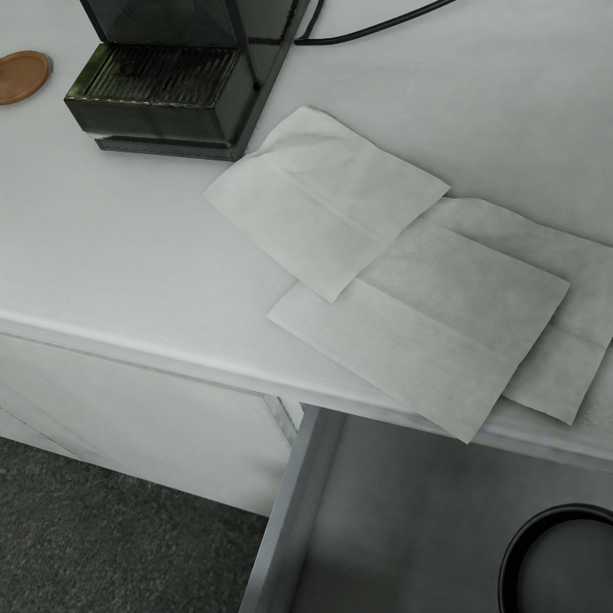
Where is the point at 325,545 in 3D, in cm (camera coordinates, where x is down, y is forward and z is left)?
(24.1, 61.5, -1.9)

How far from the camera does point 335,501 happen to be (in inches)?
25.01

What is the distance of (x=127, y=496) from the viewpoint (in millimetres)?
1413

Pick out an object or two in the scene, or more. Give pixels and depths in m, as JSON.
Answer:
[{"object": "folded paper towel", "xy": [440, 306], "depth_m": 0.499}, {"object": "black coffee machine", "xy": [231, 24], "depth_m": 0.590}]

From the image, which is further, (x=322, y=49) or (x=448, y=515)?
(x=322, y=49)

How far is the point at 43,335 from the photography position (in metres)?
0.591

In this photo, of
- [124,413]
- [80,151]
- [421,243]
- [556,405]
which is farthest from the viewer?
[124,413]

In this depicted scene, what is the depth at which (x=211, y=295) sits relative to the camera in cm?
55.7

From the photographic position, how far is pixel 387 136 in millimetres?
623

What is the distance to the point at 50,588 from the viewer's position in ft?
4.378

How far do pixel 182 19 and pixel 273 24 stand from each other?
108 mm

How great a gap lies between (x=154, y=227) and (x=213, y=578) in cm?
94.0

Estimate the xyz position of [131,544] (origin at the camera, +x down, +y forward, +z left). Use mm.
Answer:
(528, 1354, 389)

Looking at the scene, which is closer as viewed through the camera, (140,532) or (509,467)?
(509,467)

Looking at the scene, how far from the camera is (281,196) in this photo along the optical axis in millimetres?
602

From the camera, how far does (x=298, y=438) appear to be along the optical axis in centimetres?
61.0

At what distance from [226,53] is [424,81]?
21.1 cm
